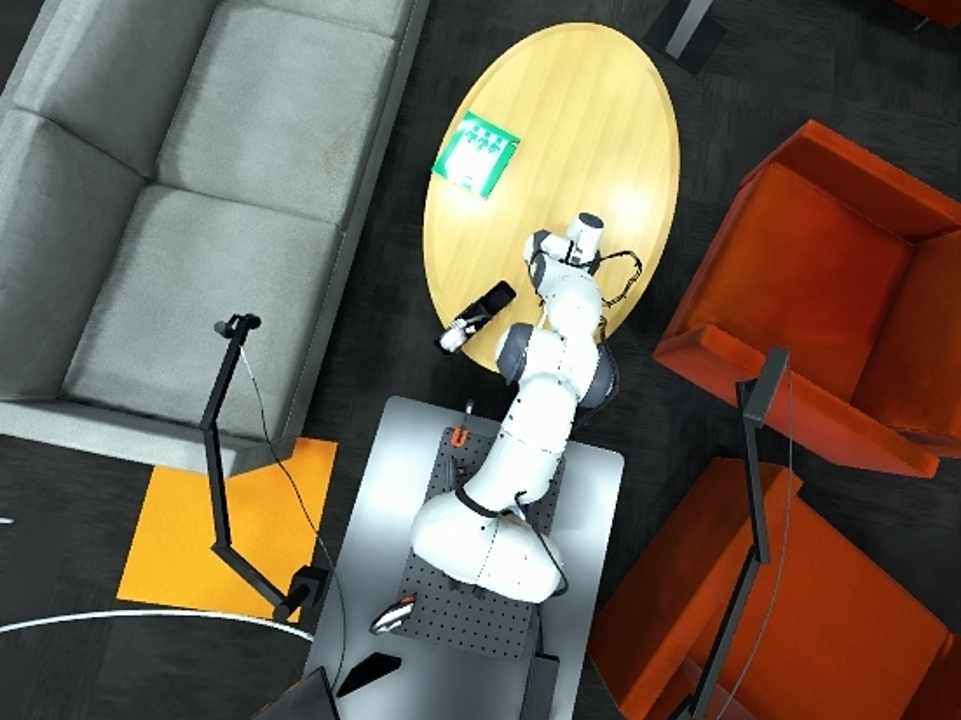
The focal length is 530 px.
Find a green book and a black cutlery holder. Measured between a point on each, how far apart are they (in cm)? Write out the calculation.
Green book: at (489, 157), depth: about 162.2 cm
Black cutlery holder: at (501, 297), depth: about 153.1 cm
Difference across the image: about 43.3 cm
Depth difference = 162.2 - 153.1 = 9.1 cm
Straight-line distance = sqrt(difference across the image^2 + depth difference^2) = sqrt(43.3^2 + 9.1^2) = 44.2 cm
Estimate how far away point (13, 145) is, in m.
1.26
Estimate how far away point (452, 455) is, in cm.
124.8
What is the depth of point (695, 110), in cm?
234.5
